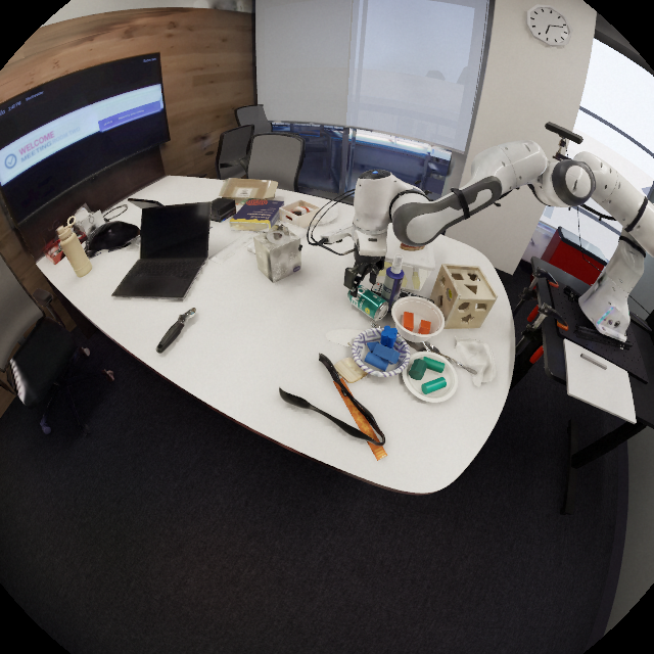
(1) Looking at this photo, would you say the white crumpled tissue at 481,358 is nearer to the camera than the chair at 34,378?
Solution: yep
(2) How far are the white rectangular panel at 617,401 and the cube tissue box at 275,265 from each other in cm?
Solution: 110.0
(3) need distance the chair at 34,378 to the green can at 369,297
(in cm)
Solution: 166.1
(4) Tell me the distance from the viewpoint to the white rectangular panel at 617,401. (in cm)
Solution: 46.3
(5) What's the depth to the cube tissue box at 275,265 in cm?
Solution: 87.6
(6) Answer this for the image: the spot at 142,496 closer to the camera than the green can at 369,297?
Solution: nope
